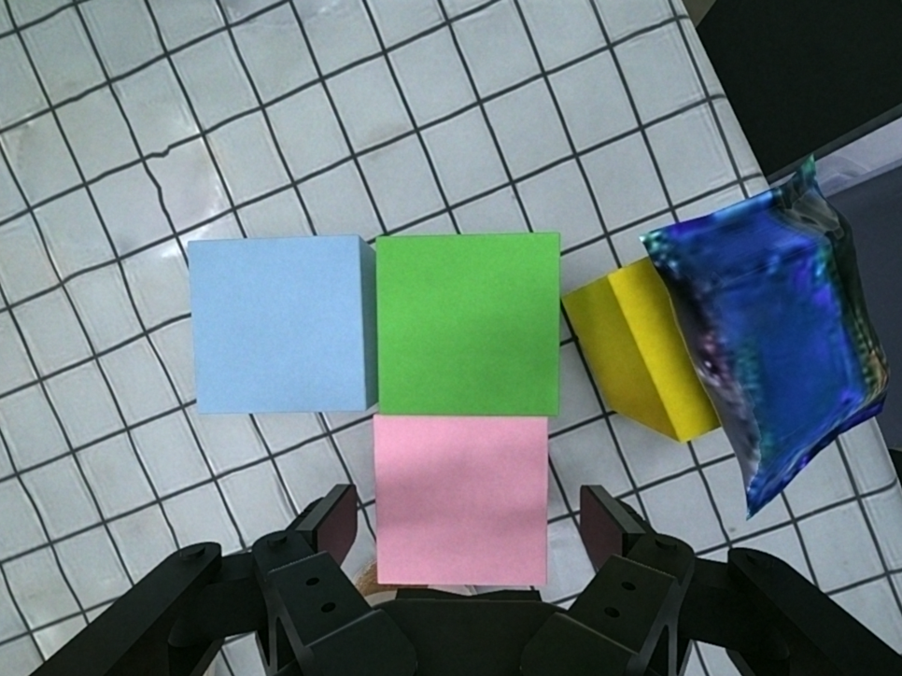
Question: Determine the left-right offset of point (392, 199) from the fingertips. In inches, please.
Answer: Best guess: 1.7 in left.

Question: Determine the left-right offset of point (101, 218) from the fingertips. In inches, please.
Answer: Best guess: 8.5 in left.

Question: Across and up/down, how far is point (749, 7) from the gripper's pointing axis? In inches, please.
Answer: Go 8.0 in right and 12.0 in up.

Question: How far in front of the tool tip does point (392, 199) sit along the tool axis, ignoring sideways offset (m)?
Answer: Point (392, 199): 0.068 m.

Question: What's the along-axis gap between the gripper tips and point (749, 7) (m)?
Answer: 0.142 m or so.

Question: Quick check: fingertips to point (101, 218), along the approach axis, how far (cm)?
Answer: Approximately 6.9 cm.

